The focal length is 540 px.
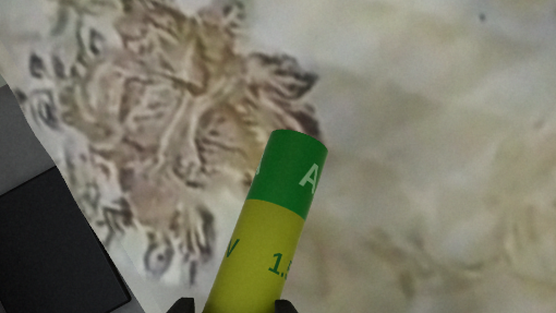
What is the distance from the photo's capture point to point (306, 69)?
209 millimetres

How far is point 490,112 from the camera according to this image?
0.209m

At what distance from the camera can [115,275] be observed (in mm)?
689

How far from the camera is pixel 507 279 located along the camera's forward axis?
207mm

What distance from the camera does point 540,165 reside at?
8.20 inches

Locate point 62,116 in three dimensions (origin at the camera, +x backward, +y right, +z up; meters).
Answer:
(-0.209, -0.083, 0.016)

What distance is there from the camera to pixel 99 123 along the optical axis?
20.9cm

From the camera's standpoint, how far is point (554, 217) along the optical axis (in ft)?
0.682

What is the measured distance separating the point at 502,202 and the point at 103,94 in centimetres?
15.8

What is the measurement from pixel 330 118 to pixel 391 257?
0.058 metres

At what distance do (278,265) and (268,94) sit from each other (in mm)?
110

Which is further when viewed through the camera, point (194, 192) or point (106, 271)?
point (106, 271)

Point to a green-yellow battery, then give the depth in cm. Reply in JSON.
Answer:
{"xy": [248, 298], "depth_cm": 10.5}

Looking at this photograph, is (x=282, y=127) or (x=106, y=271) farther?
(x=106, y=271)

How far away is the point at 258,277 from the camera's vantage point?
10.6 cm

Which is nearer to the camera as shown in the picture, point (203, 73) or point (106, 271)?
point (203, 73)

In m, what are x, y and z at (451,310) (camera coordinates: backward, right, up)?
(-0.207, 0.066, -0.058)

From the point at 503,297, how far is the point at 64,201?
0.602 meters
